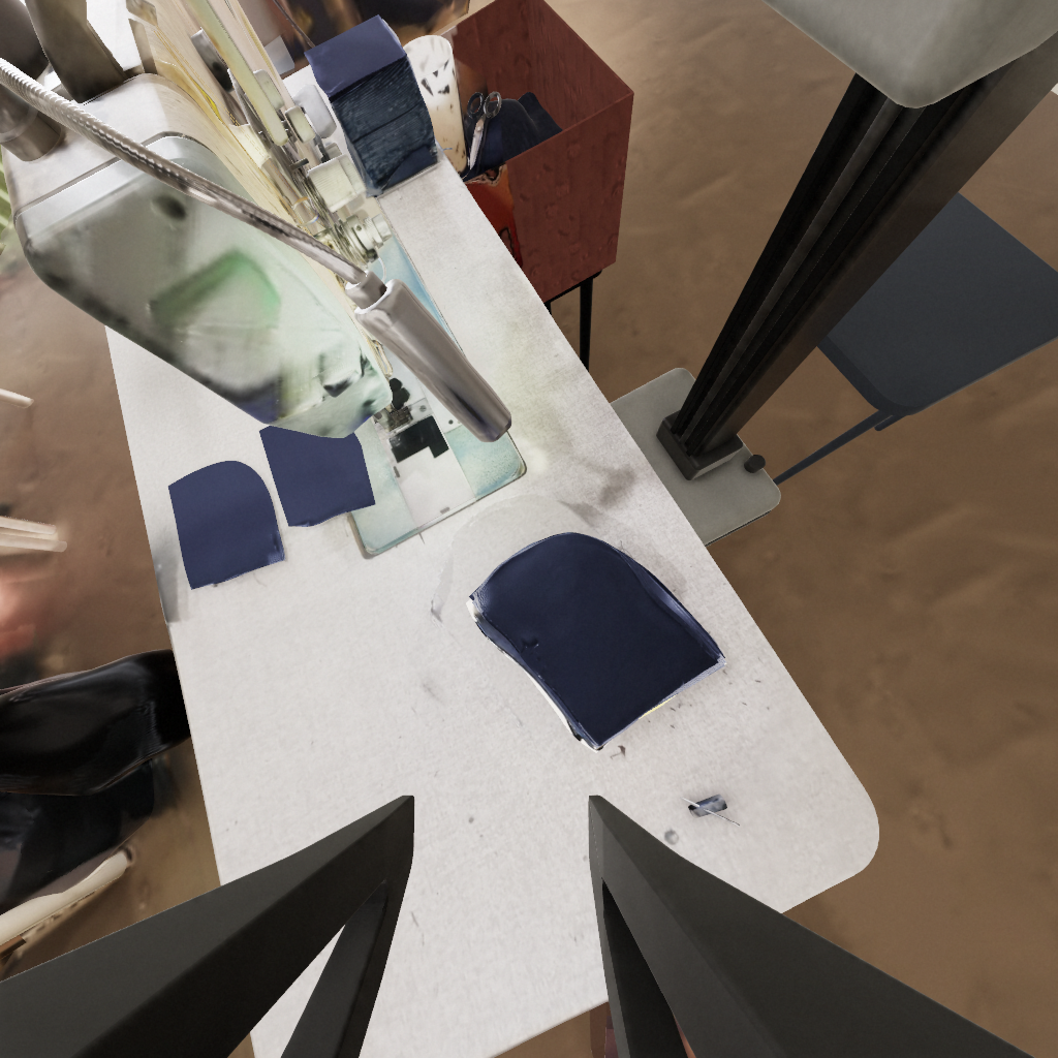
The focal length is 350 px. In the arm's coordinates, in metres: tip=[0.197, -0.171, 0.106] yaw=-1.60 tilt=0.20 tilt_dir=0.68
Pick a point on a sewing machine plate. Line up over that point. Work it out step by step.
Sewing machine plate: pixel (438, 489)
Where the gripper would land: (552, 678)
Gap right in the picture: about -0.119 m
Gap up in the picture: about 0.165 m
Picture right, in the arm's axes = (cos(yaw), sin(yaw)) = (cos(-1.60), sin(-1.60)) = (-0.029, -1.000)
Picture up, in the arm's axes = (-sin(yaw), cos(yaw)) = (1.000, -0.029)
Move = gap right * picture right + gap up * picture up = -0.119 * (-0.029, -1.000) + 0.165 * (1.000, -0.029) = (0.168, 0.114) m
New position = tip + move = (0.197, -0.171) + (0.168, 0.114) = (0.365, -0.057) m
Distance to move = sqrt(0.168^2 + 0.114^2) = 0.203 m
Lined up to begin with (within 0.02 m)? 0.203 >= 0.02, so no
